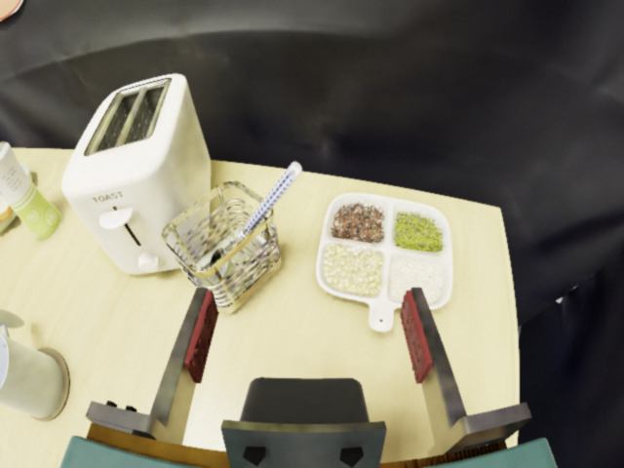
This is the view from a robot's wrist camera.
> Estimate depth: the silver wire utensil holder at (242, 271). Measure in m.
0.305
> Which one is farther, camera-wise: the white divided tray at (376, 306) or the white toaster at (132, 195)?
white divided tray
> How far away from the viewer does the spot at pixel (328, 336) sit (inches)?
12.9
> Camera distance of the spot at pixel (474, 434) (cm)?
7.3
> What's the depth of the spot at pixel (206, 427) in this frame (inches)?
10.6
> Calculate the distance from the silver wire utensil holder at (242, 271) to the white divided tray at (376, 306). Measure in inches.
5.6
